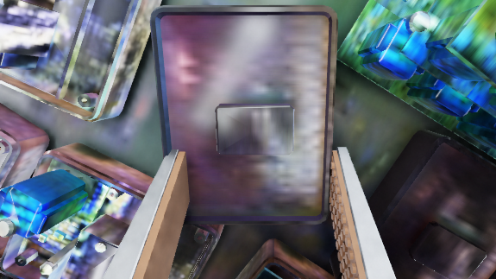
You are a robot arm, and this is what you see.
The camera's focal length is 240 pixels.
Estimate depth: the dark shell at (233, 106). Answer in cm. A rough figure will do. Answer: 10cm.
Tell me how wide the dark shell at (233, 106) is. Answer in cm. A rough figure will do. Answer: 7cm.
